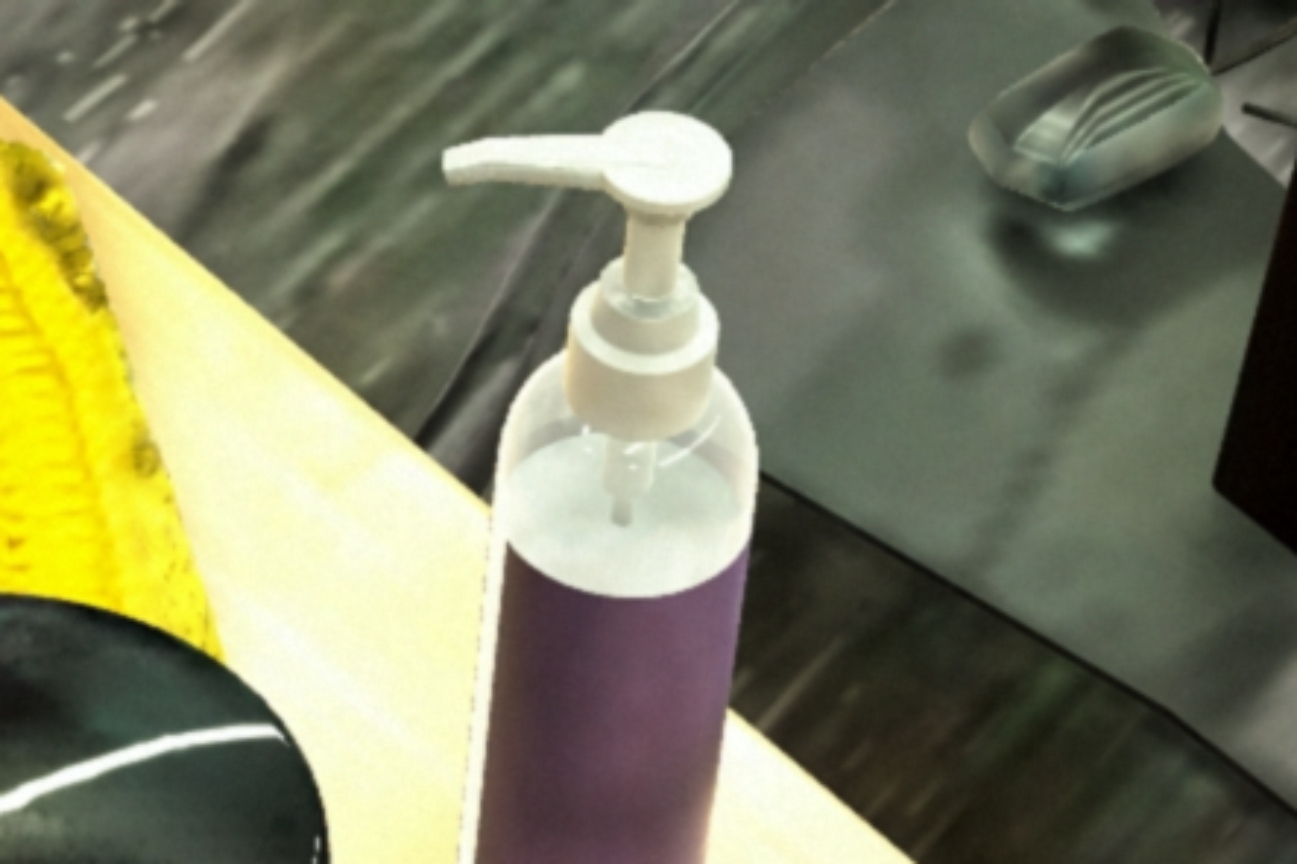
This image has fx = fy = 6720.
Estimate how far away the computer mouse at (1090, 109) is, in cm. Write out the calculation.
Physical size ~ 5.5 cm
Opposite edges: (1060, 58), (1135, 184)
Apparent size = sqrt((1135 - 1060)**2 + (184 - 58)**2) = 147 px
Depth = focal length * physical size / apparent size = 6720 * 5.5 / 147 = 251.4 cm
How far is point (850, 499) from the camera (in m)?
2.408
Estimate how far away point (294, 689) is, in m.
1.325
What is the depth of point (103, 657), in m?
1.083
